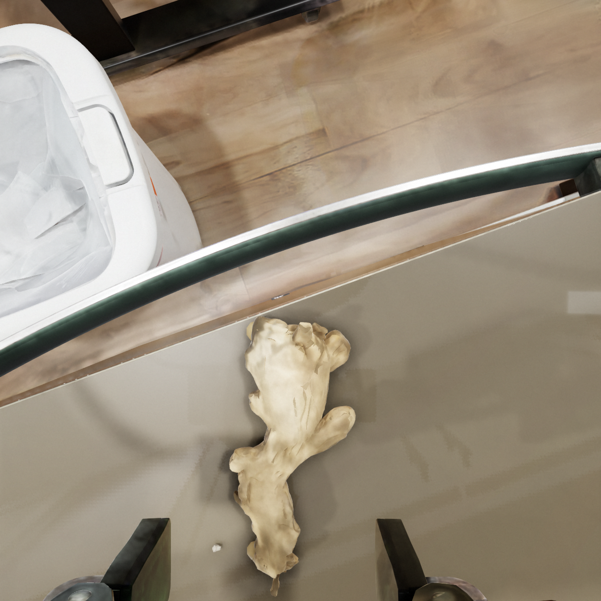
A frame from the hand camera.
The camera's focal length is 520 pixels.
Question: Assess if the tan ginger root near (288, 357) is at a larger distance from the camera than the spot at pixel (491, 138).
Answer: no

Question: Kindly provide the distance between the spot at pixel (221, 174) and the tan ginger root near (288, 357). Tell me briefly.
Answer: They're about 98.4 centimetres apart.

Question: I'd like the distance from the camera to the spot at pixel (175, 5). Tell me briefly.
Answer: I'd estimate 103.0 centimetres.

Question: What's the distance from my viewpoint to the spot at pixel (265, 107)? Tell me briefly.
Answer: I'd estimate 112.3 centimetres.

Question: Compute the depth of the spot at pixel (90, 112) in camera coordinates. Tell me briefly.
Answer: It's about 55.2 centimetres away.

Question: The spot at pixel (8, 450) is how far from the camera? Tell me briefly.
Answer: Around 21.9 centimetres.

